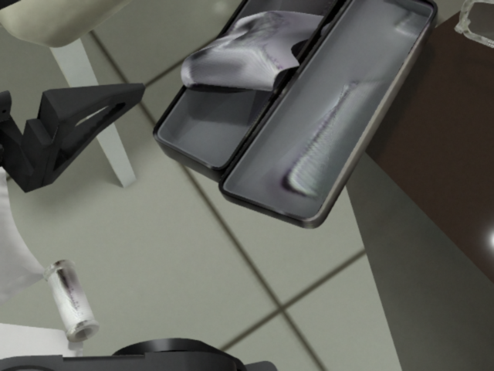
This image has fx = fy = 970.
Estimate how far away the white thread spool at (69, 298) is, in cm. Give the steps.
True size ≈ 5.3 cm
Opposite edges: (55, 262), (86, 339)
Size in the image = sqrt((86 - 55)^2 + (339 - 262)^2) = 83 px
Distance from the camera = focal length * true size / size in the image = 970 * 5.3 / 83 = 61.9 cm
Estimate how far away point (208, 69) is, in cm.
62.7
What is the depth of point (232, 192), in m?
0.616
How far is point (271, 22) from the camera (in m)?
0.632
